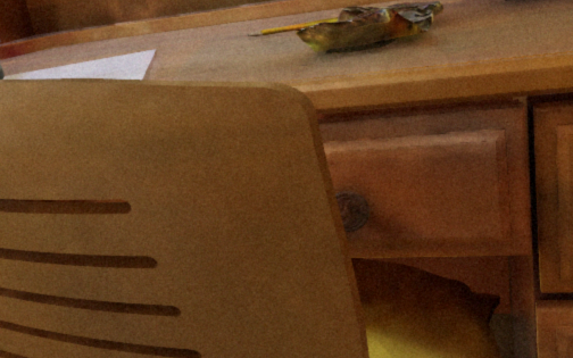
Need the closer of the shiny foil wrapper at <350, 33> and the point at <295, 123> to the camera. Use a full sentence. Between the shiny foil wrapper at <350, 33> and the point at <295, 123>, the one closer to the camera is the point at <295, 123>.
how far away is the point at <184, 119> from the camera in this shot
Use millimeters. Use a full sentence. Along the camera's viewing axis, the point at <184, 119> is 276mm out.
Say the depth of the point at <157, 332>. Use millimeters. Use a full sentence. The camera sees the point at <157, 332> at a depth of 374mm.
Could you figure out which of the point at <410, 240> and the point at <202, 155> is farther away? Use a full sentence. Of the point at <410, 240> and the point at <202, 155>, the one farther from the camera is the point at <410, 240>.
How far is the point at <217, 289> located from the shiny foil wrapper at <350, 33>? Use millimeters. Use a full sentence. As the crow flies, the point at <217, 289> to the shiny foil wrapper at <350, 33> is 261mm.
Find the depth of the point at <217, 289>. Use millimeters. Tell me briefly. The depth of the point at <217, 289> is 335mm.
